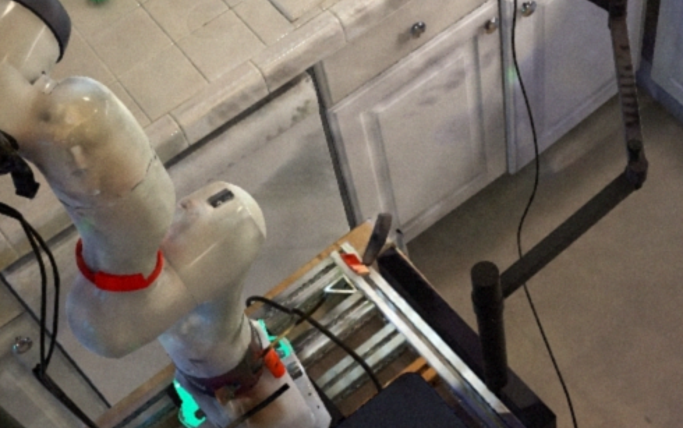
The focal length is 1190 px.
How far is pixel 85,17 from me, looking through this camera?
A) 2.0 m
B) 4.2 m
A
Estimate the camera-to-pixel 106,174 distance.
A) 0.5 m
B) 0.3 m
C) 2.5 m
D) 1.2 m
D
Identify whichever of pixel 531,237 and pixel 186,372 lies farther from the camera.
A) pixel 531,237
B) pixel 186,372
A
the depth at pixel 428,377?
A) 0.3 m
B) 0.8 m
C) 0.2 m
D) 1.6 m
D
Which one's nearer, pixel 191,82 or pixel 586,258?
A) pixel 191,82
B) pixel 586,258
A
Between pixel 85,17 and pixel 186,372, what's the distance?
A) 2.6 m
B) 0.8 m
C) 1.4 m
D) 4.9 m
B
